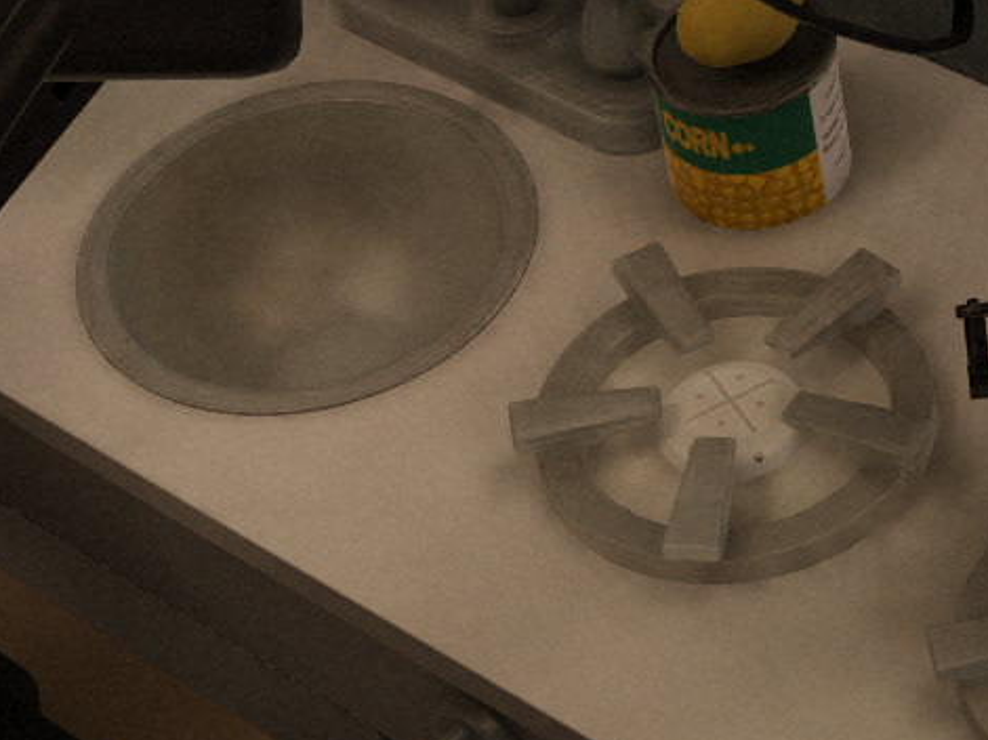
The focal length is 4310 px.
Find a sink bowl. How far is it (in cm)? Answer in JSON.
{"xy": [307, 305], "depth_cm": 155.4}
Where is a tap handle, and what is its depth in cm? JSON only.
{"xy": [633, 13], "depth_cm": 148.9}
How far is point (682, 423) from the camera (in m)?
1.389
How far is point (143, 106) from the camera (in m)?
1.561
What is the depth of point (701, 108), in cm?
142.7
